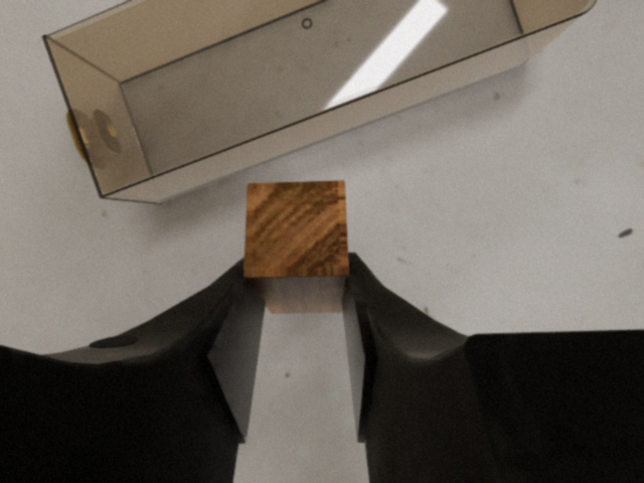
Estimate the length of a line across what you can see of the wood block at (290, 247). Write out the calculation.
Real size ~ 2.9 cm
Endpoints: (244, 248), (347, 246)
Size in the image = sqrt((347 - 244)**2 + (248 - 246)**2) = 103 px
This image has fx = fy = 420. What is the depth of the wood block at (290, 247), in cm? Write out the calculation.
Depth = focal length * real size / size in the image = 420 * 2.9 / 103 = 11.8 cm
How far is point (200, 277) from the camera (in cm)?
24.9
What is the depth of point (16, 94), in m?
0.25
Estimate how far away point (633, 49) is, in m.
0.22
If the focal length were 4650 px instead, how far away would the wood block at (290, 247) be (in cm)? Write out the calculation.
Depth = focal length * real size / size in the image = 4650 * 2.9 / 103 = 130.9 cm
